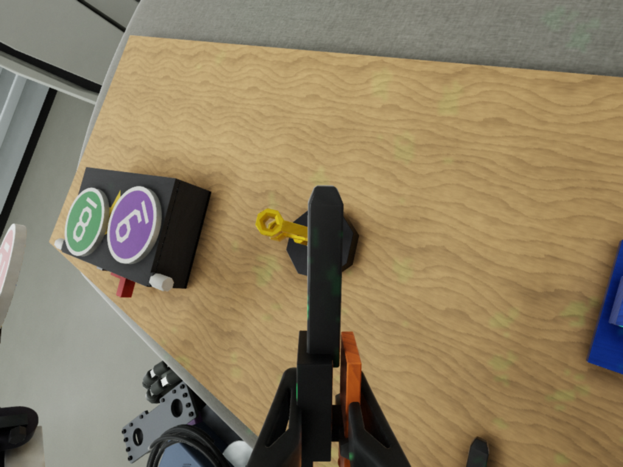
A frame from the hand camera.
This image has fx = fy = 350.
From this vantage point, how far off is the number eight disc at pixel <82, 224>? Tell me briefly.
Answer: About 308 millimeters.
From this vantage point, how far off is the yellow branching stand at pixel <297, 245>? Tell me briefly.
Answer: About 229 millimeters.
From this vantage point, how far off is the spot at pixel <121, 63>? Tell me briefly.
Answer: About 409 millimeters.
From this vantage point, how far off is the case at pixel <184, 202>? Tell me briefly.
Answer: About 272 millimeters.
